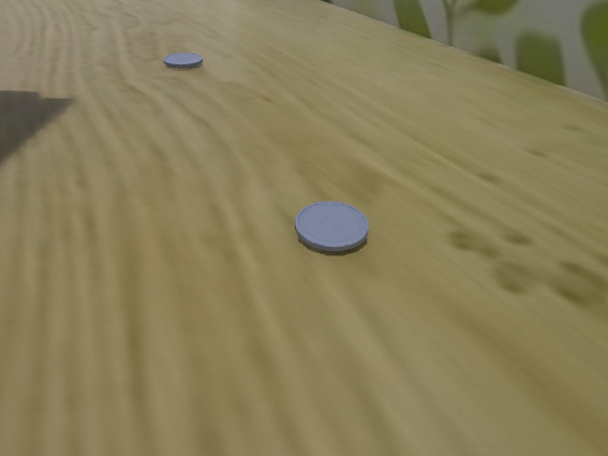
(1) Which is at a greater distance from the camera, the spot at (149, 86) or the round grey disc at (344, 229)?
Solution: The spot at (149, 86)
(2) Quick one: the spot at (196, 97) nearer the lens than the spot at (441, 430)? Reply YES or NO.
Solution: NO
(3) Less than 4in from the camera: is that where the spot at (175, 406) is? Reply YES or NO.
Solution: YES
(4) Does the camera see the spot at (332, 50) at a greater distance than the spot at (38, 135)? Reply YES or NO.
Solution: YES
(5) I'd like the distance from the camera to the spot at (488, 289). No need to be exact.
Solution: 4in
